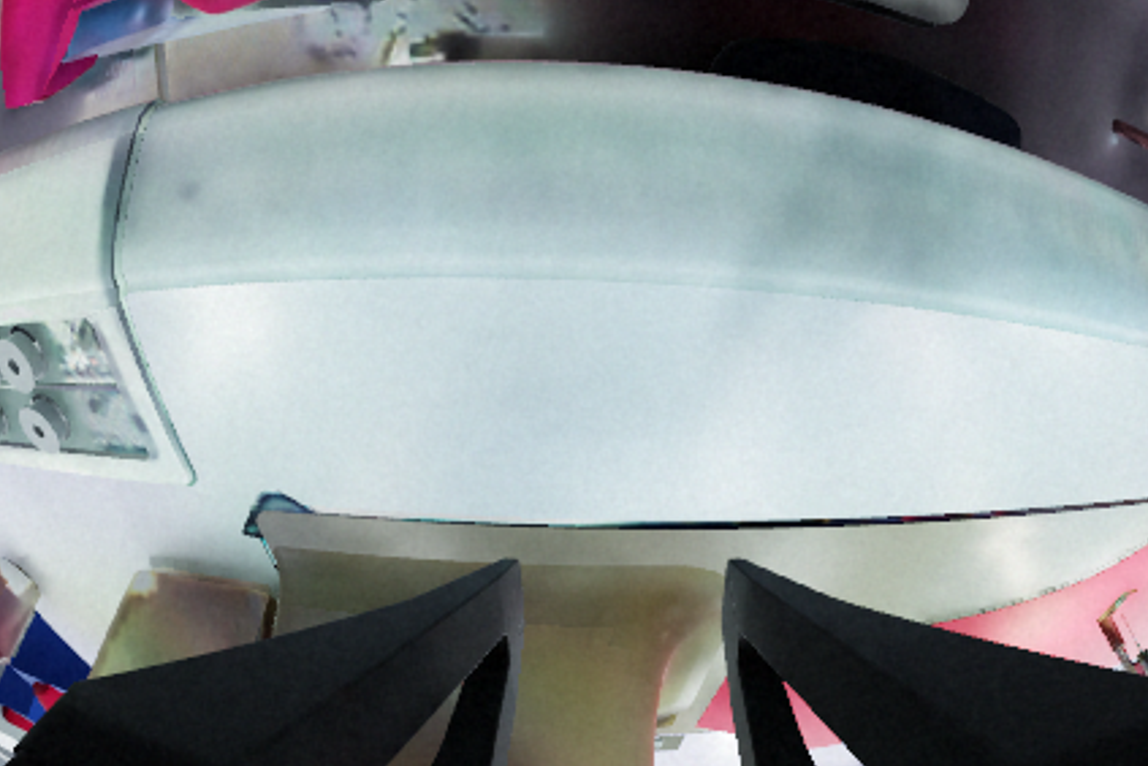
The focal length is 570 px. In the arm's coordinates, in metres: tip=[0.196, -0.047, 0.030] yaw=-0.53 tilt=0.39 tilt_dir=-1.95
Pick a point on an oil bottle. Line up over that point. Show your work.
Oil bottle: at (4, 582)
Where the gripper would land: (608, 396)
Gap right in the picture: about -0.336 m
Gap up in the picture: about -0.094 m
Picture right, in the arm's axes = (cos(yaw), sin(yaw)) = (cos(-0.53), sin(-0.53)) = (0.863, -0.506)
Picture up, in the arm's axes = (-sin(yaw), cos(yaw)) = (0.506, 0.863)
Move = gap right * picture right + gap up * picture up = -0.336 * (0.863, -0.506) + (-0.094) * (0.506, 0.863) = (-0.338, 0.089) m
Goal = tip + move = (0.196, -0.047) + (-0.338, 0.089) = (-0.142, 0.042) m
Length of the move = sqrt((-0.338)^2 + 0.089^2) = 0.350 m
Lined up to begin with (within 0.02 m)? 0.350 >= 0.02, so no
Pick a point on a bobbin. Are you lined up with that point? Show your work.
Bobbin: at (52, 430)
Where the gripper would land: (608, 396)
Gap right in the picture: about -0.184 m
Gap up in the picture: about 0.004 m
Picture right, in the arm's axes = (cos(yaw), sin(yaw)) = (cos(-0.53), sin(-0.53)) = (0.863, -0.506)
Picture up, in the arm's axes = (-sin(yaw), cos(yaw)) = (0.506, 0.863)
Move = gap right * picture right + gap up * picture up = -0.184 * (0.863, -0.506) + 0.004 * (0.506, 0.863) = (-0.157, 0.097) m
Goal = tip + move = (0.196, -0.047) + (-0.157, 0.097) = (0.039, 0.050) m
Length of the move = sqrt((-0.157)^2 + 0.097^2) = 0.185 m
Lined up (within 0.02 m)? 0.185 >= 0.02, so no
